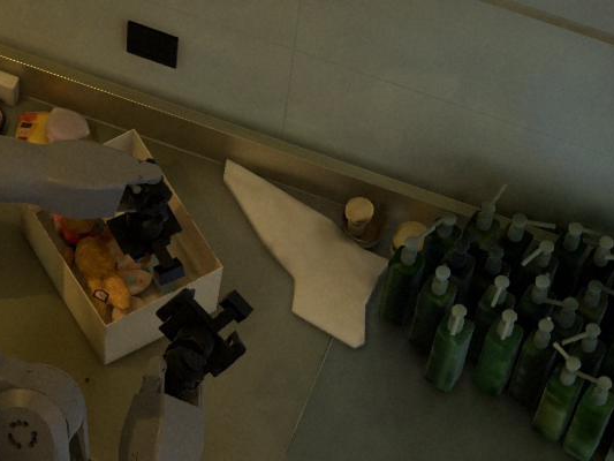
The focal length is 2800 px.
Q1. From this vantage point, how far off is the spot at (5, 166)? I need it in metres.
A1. 4.20

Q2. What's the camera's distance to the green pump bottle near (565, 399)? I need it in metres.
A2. 4.37

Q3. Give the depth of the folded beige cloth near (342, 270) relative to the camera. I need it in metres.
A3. 4.59

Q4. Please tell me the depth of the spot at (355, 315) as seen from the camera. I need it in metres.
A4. 4.57

